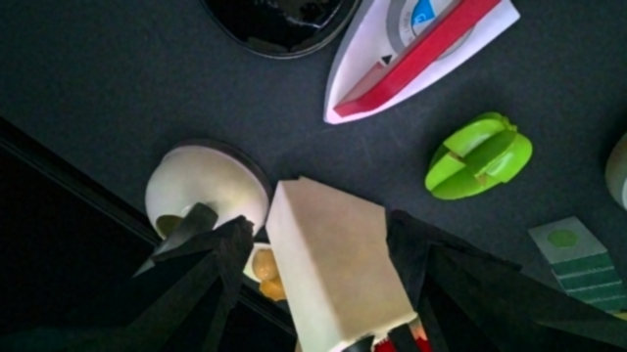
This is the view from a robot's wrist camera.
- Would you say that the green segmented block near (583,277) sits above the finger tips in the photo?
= no
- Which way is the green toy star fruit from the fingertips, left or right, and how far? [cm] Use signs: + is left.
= -10.5
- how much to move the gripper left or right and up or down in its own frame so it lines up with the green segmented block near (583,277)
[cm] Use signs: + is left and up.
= -22.7, -10.0
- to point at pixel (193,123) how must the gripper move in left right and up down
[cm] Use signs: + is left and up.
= 11.9, 1.8
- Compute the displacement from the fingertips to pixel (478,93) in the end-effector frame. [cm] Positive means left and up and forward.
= -11.5, 4.7, 9.9
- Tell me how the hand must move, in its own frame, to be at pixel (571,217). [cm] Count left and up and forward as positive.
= -22.8, -5.8, 10.5
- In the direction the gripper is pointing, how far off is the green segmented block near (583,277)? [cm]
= 7.7
